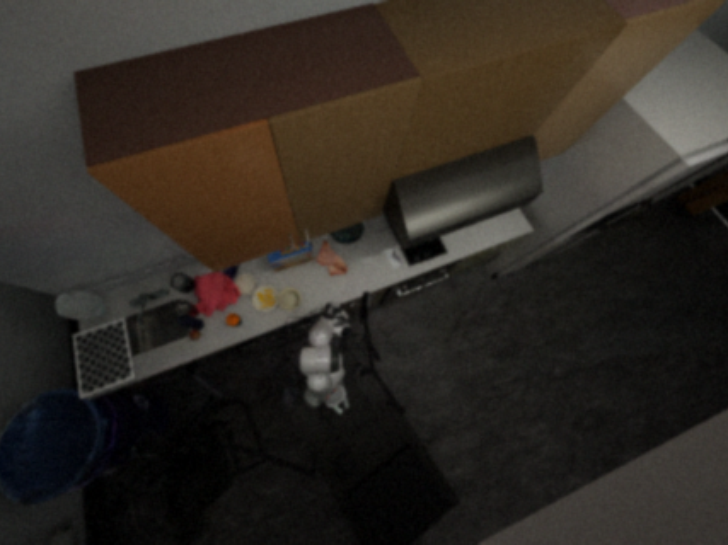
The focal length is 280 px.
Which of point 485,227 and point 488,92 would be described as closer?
point 488,92

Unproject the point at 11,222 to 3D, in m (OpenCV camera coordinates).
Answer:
(-1.451, -0.206, 1.007)

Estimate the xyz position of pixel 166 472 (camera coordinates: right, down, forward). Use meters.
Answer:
(-1.363, 1.365, 1.781)

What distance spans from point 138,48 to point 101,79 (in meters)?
0.14

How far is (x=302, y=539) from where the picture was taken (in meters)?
2.12

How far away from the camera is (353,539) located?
216.7 cm

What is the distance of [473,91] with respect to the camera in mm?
965

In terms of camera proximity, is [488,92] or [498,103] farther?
[498,103]

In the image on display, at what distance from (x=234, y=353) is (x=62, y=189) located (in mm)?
1844

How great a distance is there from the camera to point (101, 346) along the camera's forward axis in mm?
1586

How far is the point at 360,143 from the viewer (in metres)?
0.96

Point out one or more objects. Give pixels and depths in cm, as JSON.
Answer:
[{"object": "brown cabinet door", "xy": [324, 181], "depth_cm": 105.8}, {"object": "translucent plastic water jug", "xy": [96, 307], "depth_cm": 159.6}, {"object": "white grid board", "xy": [104, 349], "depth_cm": 158.4}, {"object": "recycling bin", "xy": [77, 424], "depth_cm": 183.4}]

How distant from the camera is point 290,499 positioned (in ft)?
7.18

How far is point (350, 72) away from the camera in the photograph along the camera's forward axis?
31.84 inches

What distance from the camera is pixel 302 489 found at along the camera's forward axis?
222.2 cm

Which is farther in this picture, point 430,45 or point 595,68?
point 595,68

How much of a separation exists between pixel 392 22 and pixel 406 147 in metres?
0.37

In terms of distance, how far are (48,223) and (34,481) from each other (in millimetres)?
1598
